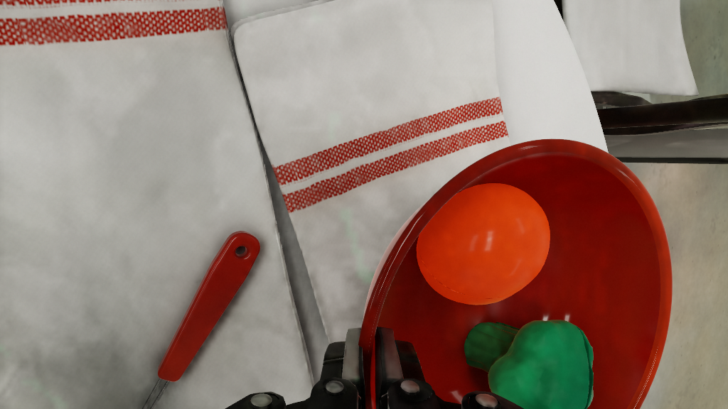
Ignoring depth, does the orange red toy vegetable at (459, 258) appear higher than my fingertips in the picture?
Yes.
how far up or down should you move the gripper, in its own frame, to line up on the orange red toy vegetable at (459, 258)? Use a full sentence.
Looking through the wrist camera, the vertical separation between the gripper's forward line and the orange red toy vegetable at (459, 258) is 3.4 cm up.
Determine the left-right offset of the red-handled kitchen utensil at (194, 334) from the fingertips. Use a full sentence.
To line the gripper up with the red-handled kitchen utensil at (194, 334), it needs to move 8.0 cm to the left.
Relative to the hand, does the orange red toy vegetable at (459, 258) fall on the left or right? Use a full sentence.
For alignment with the orange red toy vegetable at (459, 258), the direction of travel is right.
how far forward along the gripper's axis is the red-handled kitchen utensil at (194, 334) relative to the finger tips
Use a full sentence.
In the gripper's forward direction, the gap from the tips to the red-handled kitchen utensil at (194, 334) measures 3.6 cm.
